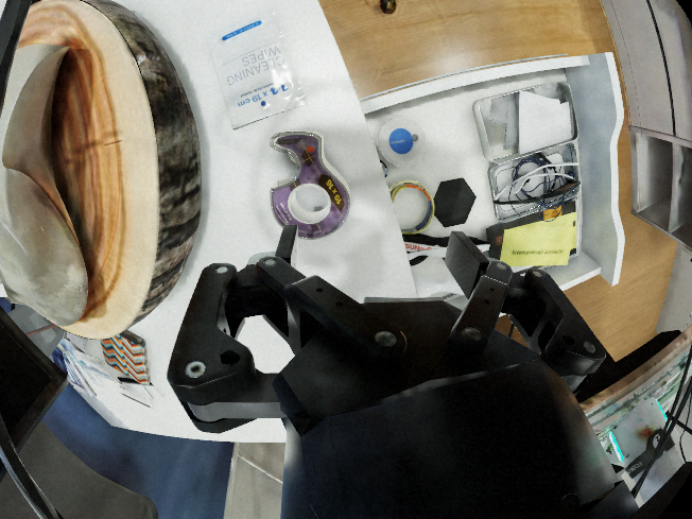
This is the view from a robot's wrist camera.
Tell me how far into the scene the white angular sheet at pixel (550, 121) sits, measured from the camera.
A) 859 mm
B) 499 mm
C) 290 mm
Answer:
C
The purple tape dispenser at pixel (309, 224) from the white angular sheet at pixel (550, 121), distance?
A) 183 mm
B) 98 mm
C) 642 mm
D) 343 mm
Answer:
D
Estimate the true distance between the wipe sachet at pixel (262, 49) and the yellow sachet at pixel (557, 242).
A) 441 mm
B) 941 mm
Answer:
A
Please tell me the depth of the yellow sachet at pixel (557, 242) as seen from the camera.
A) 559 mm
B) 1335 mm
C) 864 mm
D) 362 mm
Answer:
D
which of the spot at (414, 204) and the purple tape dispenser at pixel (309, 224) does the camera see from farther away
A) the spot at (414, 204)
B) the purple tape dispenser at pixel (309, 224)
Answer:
A
